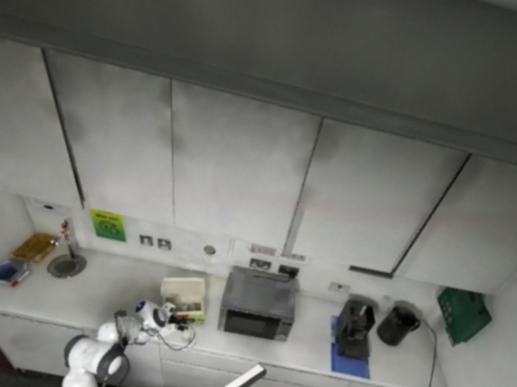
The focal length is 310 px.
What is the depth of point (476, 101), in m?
1.37
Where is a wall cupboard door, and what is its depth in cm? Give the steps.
Position in the image: (224, 165)
Opposite edges: (173, 151), (302, 184)
Size in the image = √((302 - 173)² + (184 - 151)²) = 133 px
True size ≈ 58.6 cm
Distance = focal length × true size / size in the image = 310 × 58.6 / 133 = 136.6 cm
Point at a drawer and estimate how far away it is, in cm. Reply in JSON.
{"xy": [275, 370], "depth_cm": 191.7}
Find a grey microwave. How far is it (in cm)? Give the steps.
Position in the image: (272, 302)
Opposite edges: (221, 300), (294, 313)
Size in the image = √((294 - 221)² + (313 - 300)²) = 74 px
True size ≈ 43.2 cm
Distance = focal length × true size / size in the image = 310 × 43.2 / 74 = 181.0 cm
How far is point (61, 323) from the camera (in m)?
1.78
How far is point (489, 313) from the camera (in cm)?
176.3
